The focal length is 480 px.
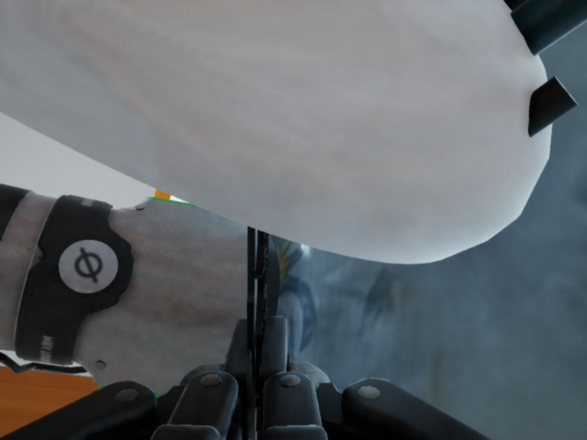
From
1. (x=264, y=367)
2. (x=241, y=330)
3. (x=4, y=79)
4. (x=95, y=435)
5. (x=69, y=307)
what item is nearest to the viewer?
(x=4, y=79)

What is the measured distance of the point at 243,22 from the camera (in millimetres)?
63

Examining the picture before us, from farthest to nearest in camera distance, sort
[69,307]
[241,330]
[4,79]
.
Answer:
[69,307] > [241,330] > [4,79]

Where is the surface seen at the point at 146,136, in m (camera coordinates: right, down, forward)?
(-0.020, -0.012, 0.067)

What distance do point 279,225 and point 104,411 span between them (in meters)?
0.057

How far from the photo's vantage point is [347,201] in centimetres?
8.3

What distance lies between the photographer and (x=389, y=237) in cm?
9.7

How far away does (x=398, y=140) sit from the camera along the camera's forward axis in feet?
0.261

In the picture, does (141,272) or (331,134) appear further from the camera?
(141,272)

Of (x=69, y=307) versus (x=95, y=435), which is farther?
(x=69, y=307)

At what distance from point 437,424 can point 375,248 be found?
38 millimetres

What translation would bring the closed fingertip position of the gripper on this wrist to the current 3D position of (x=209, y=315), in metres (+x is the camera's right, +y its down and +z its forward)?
(-0.046, 0.021, 0.159)

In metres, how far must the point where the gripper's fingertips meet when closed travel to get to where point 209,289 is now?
0.169

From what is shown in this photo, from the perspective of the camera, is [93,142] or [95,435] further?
[95,435]

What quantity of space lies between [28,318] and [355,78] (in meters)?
0.291

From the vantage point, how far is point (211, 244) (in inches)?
13.48

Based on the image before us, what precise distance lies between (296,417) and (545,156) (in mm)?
88

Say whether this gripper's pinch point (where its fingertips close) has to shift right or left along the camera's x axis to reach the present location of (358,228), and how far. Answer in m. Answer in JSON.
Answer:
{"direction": "right", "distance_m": 0.023}

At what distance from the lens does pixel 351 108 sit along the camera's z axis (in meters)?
0.073

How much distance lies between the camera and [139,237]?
330mm

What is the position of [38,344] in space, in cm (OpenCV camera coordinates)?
(-16.1, 7.8, 30.4)

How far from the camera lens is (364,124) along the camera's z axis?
0.075 meters

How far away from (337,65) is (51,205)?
1.007 ft

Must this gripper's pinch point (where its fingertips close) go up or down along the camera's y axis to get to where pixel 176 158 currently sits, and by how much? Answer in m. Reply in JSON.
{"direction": "up", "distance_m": 0.051}

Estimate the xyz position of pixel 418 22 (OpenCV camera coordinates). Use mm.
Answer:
(20, -32, 78)

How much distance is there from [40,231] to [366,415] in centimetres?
27.3

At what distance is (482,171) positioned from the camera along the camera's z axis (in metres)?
0.096
